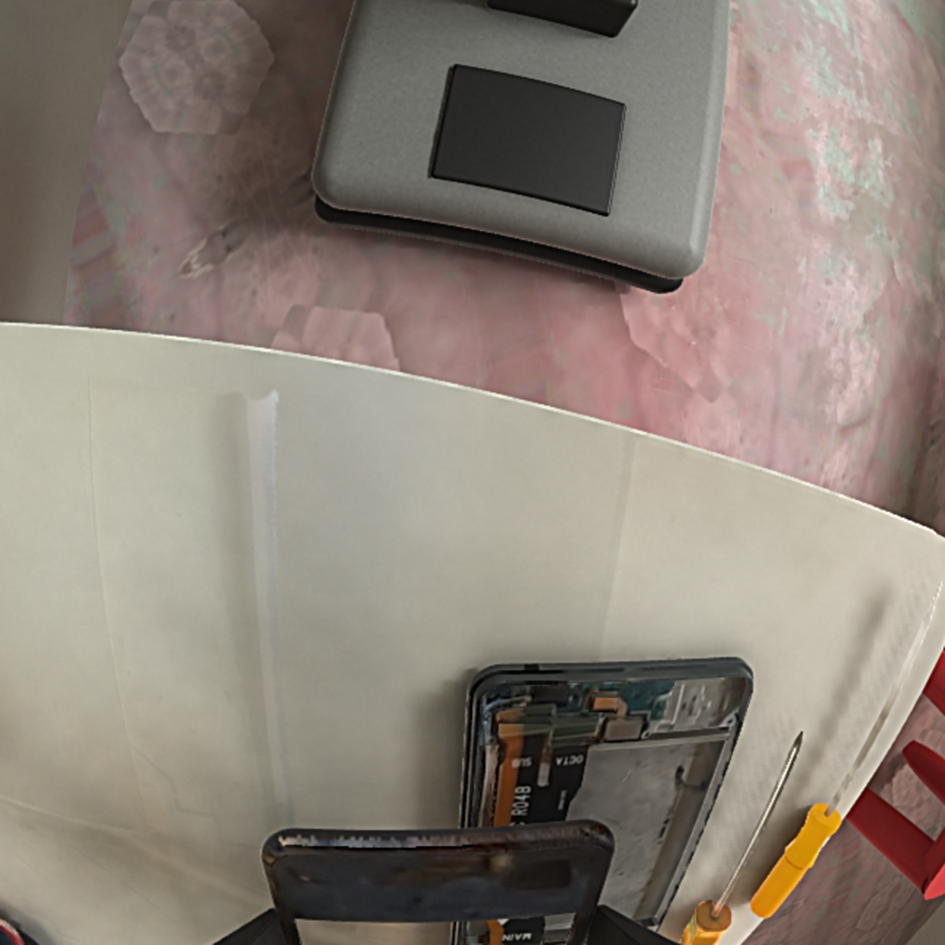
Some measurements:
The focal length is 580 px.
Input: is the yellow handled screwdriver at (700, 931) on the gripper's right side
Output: Yes
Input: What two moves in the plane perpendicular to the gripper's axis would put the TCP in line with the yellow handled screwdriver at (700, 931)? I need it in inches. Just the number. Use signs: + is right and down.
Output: 3.7, 1.7
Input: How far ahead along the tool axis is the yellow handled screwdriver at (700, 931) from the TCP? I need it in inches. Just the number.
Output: 1.3
